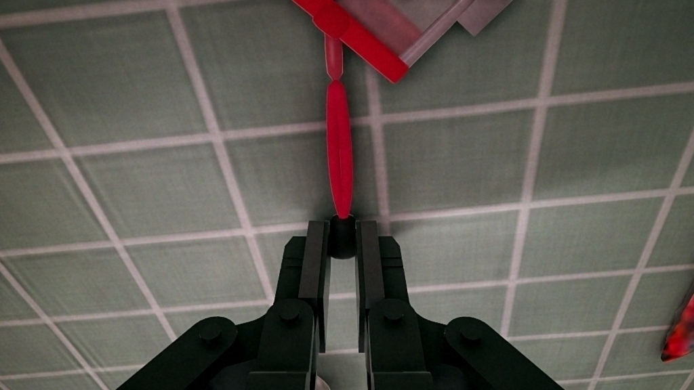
Tell me how far into the scene the spot at <641, 205> sits, measured from the camera. In meters, please. 0.160
Can you tell me which is farther away, the spot at <486, 143> or the spot at <234, 351>? spot at <486, 143>
For this image, determine the depth of the spot at <610, 115>. In meters, please. 0.138
What's the depth to the spot at <149, 88>? In meters, please. 0.131
Work out how far the spot at <408, 84> is from the camera's viewpoint. In meters, please. 0.131
Estimate how far from the lens the spot at <222, 33> is. In meters, please. 0.122
